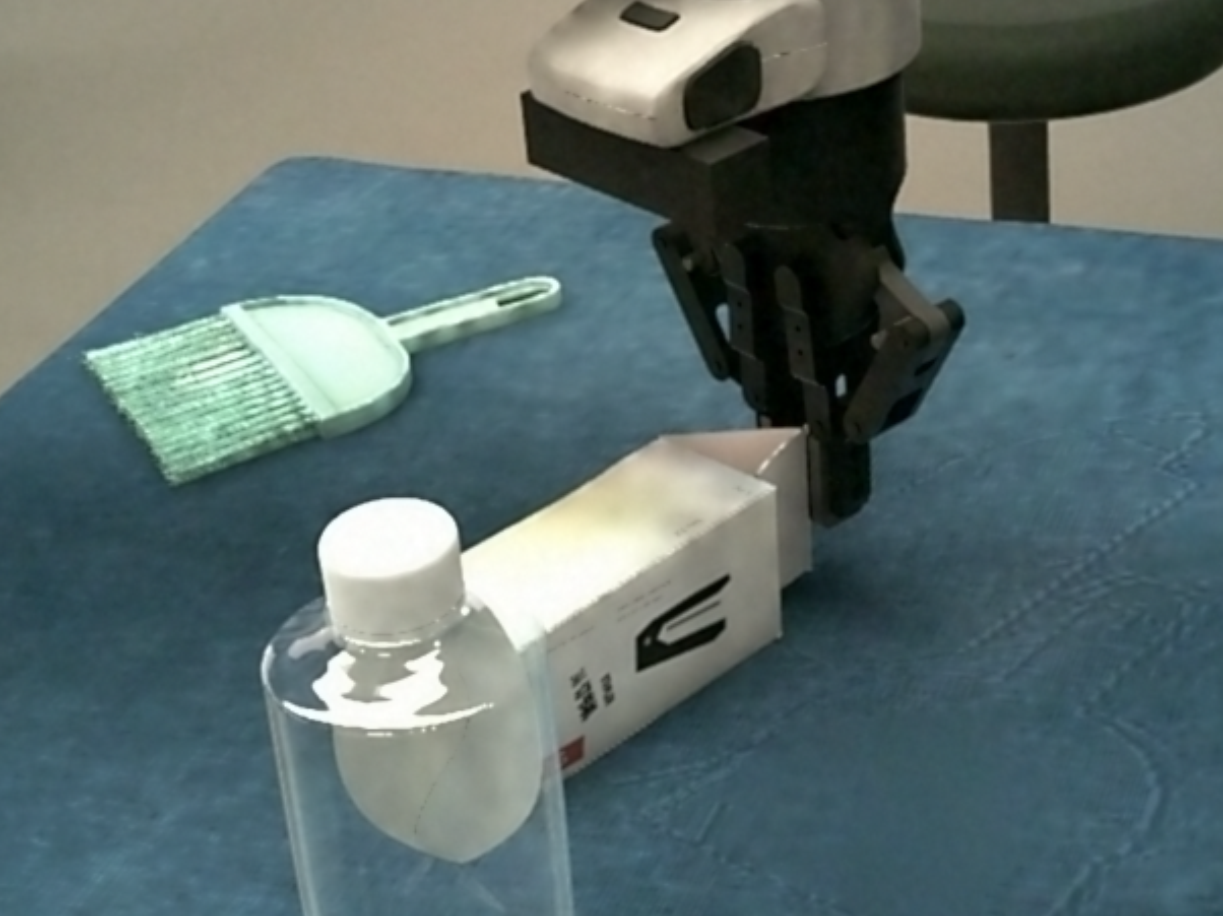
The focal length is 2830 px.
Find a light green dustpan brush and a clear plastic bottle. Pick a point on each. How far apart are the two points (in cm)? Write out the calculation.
Light green dustpan brush: pixel (289, 382), depth ≈ 114.9 cm
Clear plastic bottle: pixel (454, 817), depth ≈ 60.3 cm
Gap in the image plane ≈ 13.0 cm
Depth gap = 114.9 - 60.3 = 54.6 cm
Straight-line distance = sqrt(gap in the image plane^2 + depth gap^2) = sqrt(13.0^2 + 54.6^2) = 56.1 cm
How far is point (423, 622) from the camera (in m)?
0.600
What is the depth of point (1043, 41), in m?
1.862
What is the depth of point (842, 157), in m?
0.908
